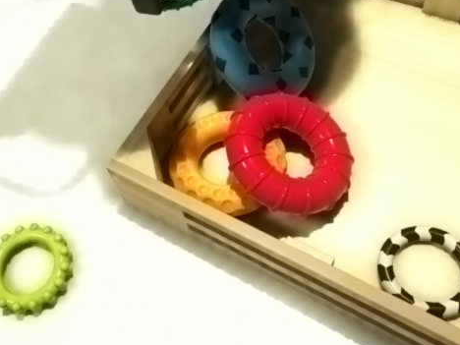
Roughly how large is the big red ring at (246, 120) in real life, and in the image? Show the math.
Actual size ≈ 9.1 cm
Opposite edges: (223, 141), (351, 166)
Apparent size = sqrt((351 - 223)^2 + (166 - 141)^2) = 130 px
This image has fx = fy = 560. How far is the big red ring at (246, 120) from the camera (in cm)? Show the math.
Depth = focal length * actual size / apparent size = 560 * 9.1 / 130 = 39.2 cm
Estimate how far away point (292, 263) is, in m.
0.34
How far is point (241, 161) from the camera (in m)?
0.37
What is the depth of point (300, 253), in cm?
33.3
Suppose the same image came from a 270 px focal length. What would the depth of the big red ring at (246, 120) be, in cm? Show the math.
Depth = focal length * actual size / apparent size = 270 * 9.1 / 130 = 18.9 cm
